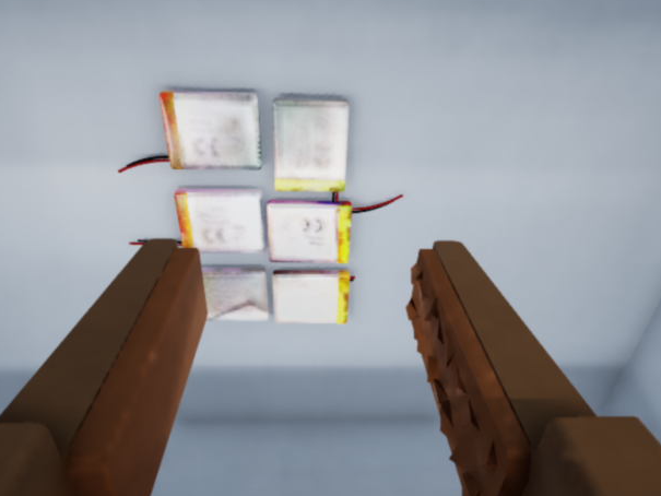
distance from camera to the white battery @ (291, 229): 14.9 centimeters
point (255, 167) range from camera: 13.8 centimeters
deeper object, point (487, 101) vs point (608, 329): point (608, 329)
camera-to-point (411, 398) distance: 19.6 centimeters
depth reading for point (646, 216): 15.6 centimeters
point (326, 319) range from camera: 16.8 centimeters
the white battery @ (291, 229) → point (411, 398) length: 9.9 centimeters
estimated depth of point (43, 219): 14.8 centimeters
